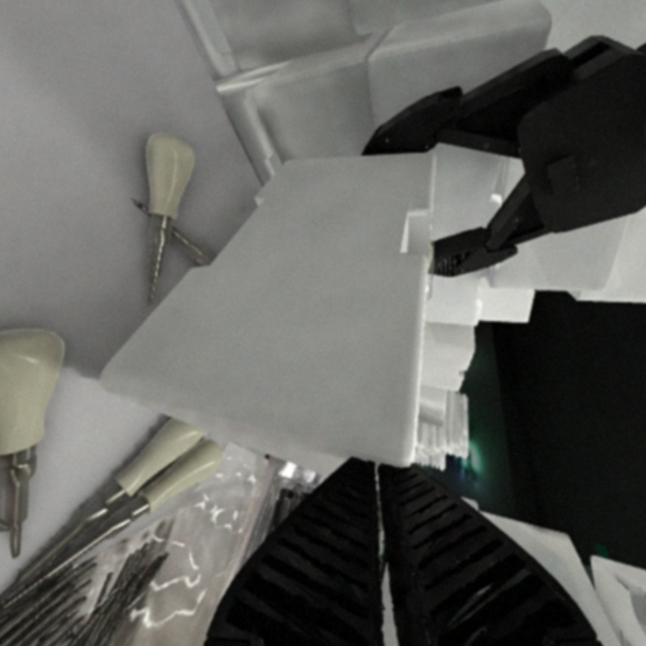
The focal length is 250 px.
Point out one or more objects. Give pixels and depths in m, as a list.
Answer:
- white foam insert (314, 313): 0.090 m
- cream handled screwdriver (164, 443): 0.183 m

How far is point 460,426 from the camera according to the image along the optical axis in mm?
1450

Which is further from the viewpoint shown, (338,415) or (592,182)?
(592,182)

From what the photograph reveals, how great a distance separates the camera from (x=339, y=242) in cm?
10.7

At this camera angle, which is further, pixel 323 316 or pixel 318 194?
pixel 318 194

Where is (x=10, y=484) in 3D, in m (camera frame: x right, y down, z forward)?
(-0.121, 0.060, 0.134)

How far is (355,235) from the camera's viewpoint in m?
0.107

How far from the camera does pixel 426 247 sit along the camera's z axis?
0.385 ft

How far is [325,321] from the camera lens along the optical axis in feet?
0.284

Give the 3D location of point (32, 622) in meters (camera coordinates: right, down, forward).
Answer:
(-0.119, 0.123, 0.152)

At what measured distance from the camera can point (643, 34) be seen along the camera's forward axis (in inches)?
4.57

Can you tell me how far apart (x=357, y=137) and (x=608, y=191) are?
0.597 ft

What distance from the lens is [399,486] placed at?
7.1 centimetres

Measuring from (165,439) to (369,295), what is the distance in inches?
6.47

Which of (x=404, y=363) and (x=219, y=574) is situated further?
(x=219, y=574)

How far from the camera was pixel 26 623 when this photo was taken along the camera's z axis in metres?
0.150

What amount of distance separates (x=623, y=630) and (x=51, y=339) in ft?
1.586

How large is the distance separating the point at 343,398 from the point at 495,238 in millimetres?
174
